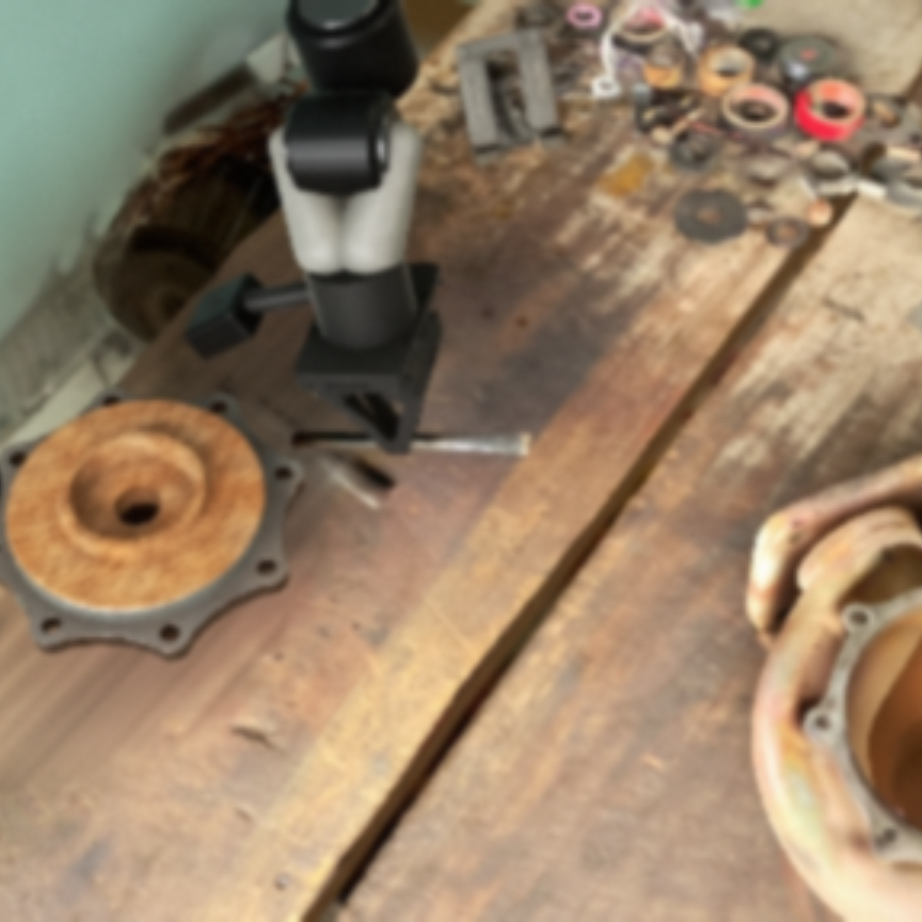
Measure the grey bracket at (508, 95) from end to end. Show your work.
True size ≈ 8.6 cm
Endpoints: (496, 35), (519, 149)
Size in the image = sqrt((519 - 496)^2 + (149 - 35)^2) = 116 px
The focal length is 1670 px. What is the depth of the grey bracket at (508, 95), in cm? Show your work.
Depth = focal length * true size / size in the image = 1670 * 8.6 / 116 = 123.8 cm
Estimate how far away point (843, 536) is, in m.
0.924
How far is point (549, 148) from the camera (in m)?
1.266
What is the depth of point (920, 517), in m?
0.957
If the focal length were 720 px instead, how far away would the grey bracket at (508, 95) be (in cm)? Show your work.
Depth = focal length * true size / size in the image = 720 * 8.6 / 116 = 53.4 cm
